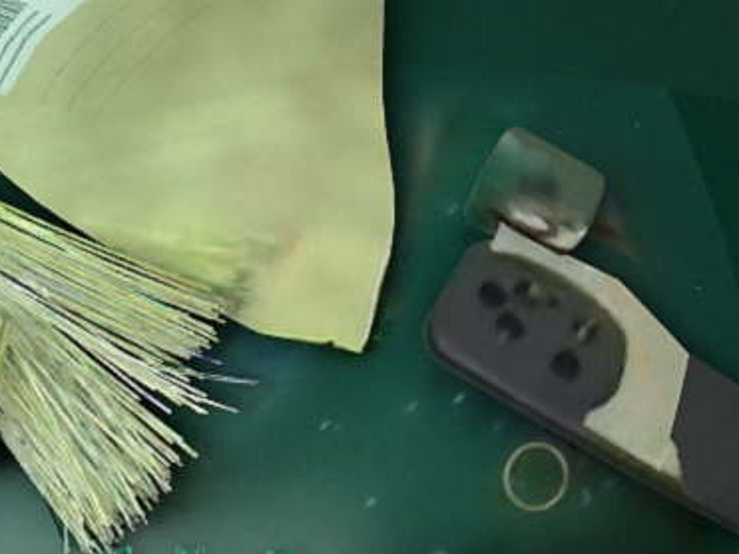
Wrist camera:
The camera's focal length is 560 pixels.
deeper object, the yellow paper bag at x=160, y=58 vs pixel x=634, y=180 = pixel x=634, y=180
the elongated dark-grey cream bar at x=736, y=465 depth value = 15.9 cm
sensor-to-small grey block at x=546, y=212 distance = 17.0 cm
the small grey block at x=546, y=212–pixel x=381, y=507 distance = 10.4 cm
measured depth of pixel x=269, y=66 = 18.9 cm
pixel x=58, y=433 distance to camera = 14.0 cm
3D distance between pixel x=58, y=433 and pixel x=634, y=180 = 23.1 cm
